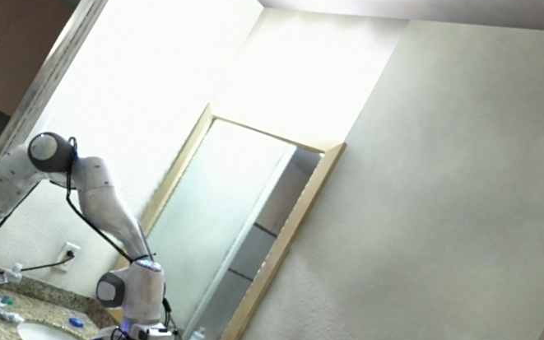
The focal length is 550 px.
- How far is it from the point at (400, 82) over to the point at (103, 255) (feet)? Answer in a sentence.
- In the real scene, the point at (400, 82) and the point at (103, 255) are separated by 4.8 feet, point to point.
- Length of the straight line joining the point at (74, 276) and the point at (407, 22) (feet)? Answer in a sentence.
- The straight-line distance between the point at (74, 276) and the point at (407, 22) is 5.5 feet.
- Tell me the distance from the viewpoint to the point at (103, 255). Report lengths in feet. Answer in a sentence.
- The camera is separated from the point at (103, 255) by 7.9 feet.
- Depth estimate for the point at (309, 285), please. Report lengths in feet. Answer in a sentence.
- The point at (309, 285) has a depth from the camera of 5.8 feet.
- Tell me the distance from the viewpoint to the point at (400, 82). Report lengths in feet. Answer in a sentence.
- The point at (400, 82) has a depth from the camera of 6.3 feet.
- How far does the point at (152, 193) lie from the point of view of this shot (feet)? Answer in a sentence.
- The camera sees the point at (152, 193) at a depth of 8.2 feet.
- How far does the point at (50, 99) lie from the point of view of this shot (feet)? Answer in a sentence.
- By my estimate, the point at (50, 99) is 6.9 feet from the camera.
- what depth is the point at (74, 276) at
Report lengths in feet. Answer in a sentence.
- Measured from the camera, the point at (74, 276) is 7.7 feet away.
